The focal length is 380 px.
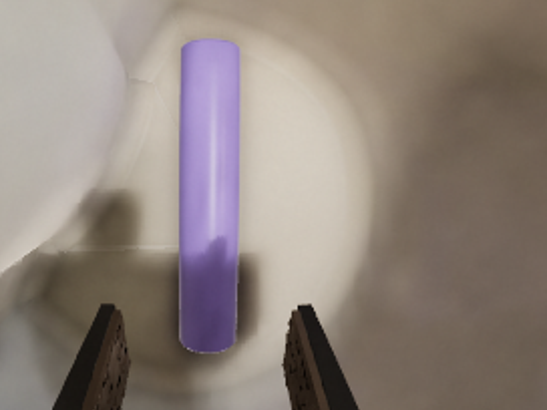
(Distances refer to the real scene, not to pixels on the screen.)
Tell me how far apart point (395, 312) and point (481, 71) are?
0.13m

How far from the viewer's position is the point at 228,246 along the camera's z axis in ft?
0.65

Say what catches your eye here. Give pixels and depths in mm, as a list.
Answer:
- purple cylinder (208, 179): 189 mm

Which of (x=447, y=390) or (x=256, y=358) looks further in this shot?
(x=256, y=358)

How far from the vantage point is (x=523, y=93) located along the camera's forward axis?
0.397 ft

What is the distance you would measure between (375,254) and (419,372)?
0.07 meters

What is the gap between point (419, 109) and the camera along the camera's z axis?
174mm

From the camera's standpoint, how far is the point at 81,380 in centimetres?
7.5

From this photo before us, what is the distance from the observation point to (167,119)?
19.7cm

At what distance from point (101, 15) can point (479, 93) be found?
149 millimetres

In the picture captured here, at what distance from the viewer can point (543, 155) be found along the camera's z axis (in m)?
0.12

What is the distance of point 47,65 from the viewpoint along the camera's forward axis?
0.227ft

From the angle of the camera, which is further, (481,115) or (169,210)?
(169,210)

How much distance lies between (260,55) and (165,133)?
6.8 centimetres

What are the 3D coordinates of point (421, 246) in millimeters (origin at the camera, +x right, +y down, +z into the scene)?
(78, 22, 193)

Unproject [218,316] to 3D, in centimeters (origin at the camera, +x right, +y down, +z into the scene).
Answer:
(-2.8, 6.0, 20.0)

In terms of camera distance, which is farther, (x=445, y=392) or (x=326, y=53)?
(x=326, y=53)

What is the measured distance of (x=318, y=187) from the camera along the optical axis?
0.722 ft
